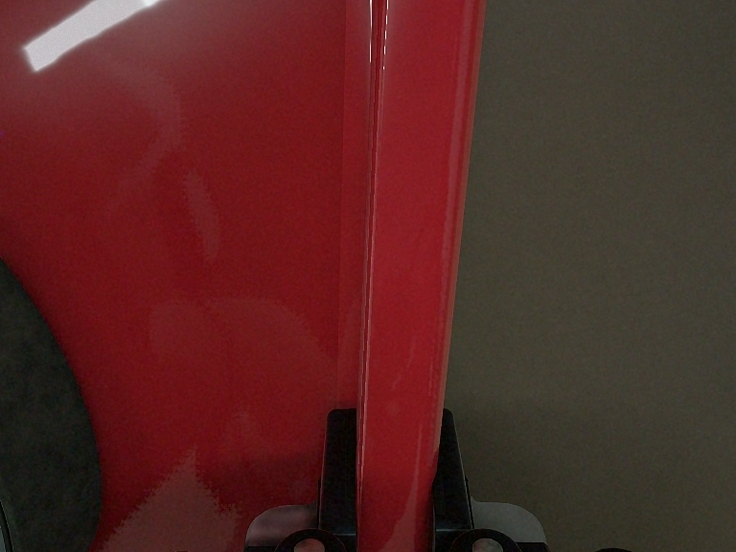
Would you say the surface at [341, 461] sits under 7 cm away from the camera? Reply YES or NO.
NO
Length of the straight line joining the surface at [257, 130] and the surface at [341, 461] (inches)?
approximately 3 in
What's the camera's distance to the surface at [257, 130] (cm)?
approximately 14 cm
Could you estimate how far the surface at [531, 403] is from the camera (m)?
approximately 0.24 m
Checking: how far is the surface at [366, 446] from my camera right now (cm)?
approximately 13 cm
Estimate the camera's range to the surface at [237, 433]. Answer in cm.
approximately 18 cm
